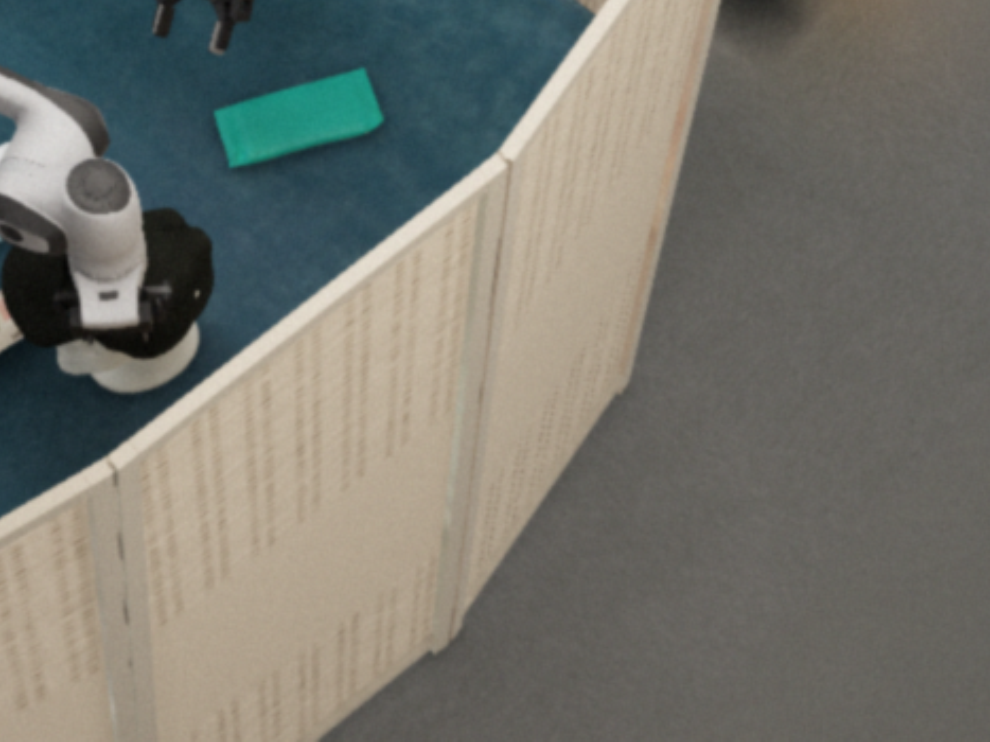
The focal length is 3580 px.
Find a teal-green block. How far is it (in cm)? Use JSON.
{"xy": [244, 143], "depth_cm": 459.8}
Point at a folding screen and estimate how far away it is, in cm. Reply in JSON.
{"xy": [361, 558], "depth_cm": 441.5}
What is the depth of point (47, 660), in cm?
383.2
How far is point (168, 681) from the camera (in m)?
4.22
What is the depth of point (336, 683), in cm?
486.4
